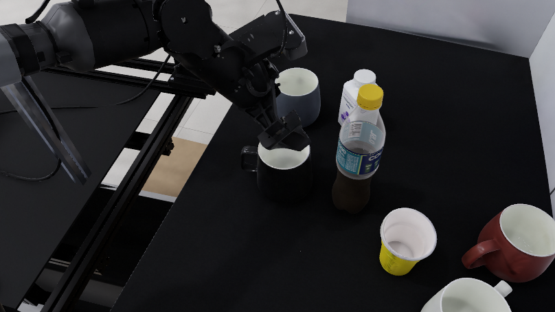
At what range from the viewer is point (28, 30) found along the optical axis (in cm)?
30.7

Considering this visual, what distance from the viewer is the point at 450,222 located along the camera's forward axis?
63.4 cm

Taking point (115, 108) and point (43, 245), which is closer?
point (43, 245)

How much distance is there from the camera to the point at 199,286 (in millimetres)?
583

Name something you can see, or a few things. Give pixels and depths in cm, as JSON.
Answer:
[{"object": "yellow cup", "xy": [406, 231], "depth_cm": 57.9}, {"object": "cola bottle", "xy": [354, 137], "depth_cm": 50.9}, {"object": "red mug", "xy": [516, 251], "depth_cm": 51.2}, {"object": "black cup", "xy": [281, 170], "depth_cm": 59.9}]

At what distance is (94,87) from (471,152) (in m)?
0.84

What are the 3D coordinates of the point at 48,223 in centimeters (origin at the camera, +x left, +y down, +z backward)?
(40.4, 11.8, -72.4)

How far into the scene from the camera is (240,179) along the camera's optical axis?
0.70m

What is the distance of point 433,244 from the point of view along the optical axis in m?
0.52

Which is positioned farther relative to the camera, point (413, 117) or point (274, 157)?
point (413, 117)

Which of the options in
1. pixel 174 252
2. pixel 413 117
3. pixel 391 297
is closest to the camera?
pixel 391 297

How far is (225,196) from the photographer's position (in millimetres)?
678

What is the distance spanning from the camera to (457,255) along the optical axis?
598 millimetres

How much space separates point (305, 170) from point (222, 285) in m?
0.21

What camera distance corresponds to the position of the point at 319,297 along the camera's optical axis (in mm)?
566

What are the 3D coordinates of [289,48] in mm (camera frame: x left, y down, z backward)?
(-13, -116, -425)

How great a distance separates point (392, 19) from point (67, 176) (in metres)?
0.79
